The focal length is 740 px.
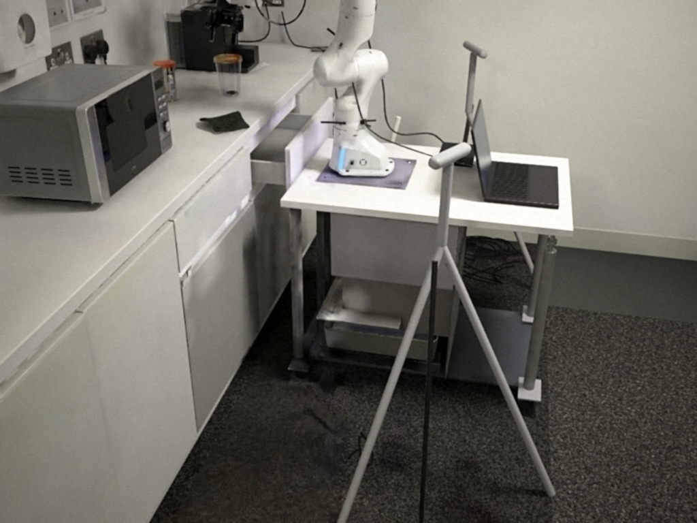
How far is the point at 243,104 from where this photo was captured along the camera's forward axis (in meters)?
2.63

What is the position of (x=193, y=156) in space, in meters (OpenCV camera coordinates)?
(-0.454, -0.309, 2.170)

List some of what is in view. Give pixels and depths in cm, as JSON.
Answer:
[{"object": "drawer", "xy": [215, 192], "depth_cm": 217.9}, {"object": "silver microwave", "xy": [54, 135], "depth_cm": 175.1}, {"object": "cabinet door", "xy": [212, 283], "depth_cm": 223.8}, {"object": "clear plastic tub", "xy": [224, 74], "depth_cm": 266.5}, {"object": "laptop", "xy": [499, 184], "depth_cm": 241.1}]

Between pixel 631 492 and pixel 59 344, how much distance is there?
1.71 metres

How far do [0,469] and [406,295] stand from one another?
1.45 m

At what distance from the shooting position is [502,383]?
2.10 m

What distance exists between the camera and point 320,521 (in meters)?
2.12

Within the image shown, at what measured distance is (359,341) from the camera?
2.59 metres

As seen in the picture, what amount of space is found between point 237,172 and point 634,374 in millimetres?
1629

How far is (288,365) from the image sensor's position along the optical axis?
9.100 ft

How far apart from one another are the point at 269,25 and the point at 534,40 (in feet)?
3.97

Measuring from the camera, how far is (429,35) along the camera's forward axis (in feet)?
10.94

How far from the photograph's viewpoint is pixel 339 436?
2.44 metres

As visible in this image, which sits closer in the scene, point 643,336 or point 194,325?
point 194,325

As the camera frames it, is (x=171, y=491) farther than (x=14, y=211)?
Yes

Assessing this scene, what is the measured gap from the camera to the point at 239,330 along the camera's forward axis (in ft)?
8.35

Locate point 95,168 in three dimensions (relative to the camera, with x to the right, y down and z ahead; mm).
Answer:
(-607, -223, 1775)

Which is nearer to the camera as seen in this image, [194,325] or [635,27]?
[194,325]
